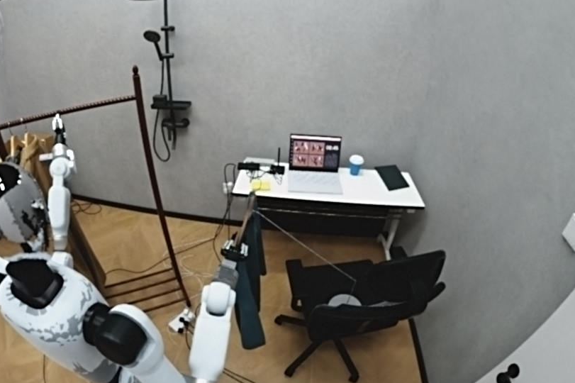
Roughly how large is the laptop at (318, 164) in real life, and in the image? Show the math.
Real size ≈ 33.7 cm
Opposite edges: (288, 163), (338, 165)
Size in the image = sqrt((338 - 288)^2 + (165 - 163)^2) = 50 px
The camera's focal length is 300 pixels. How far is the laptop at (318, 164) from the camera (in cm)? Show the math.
Distance from the camera = focal length * real size / size in the image = 300 * 33.7 / 50 = 202.2 cm
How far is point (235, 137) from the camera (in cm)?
220.3
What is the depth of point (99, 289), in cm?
150.4
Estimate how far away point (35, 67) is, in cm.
212.0
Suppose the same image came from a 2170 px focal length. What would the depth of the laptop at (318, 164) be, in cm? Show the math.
Distance from the camera = focal length * real size / size in the image = 2170 * 33.7 / 50 = 1462.6 cm
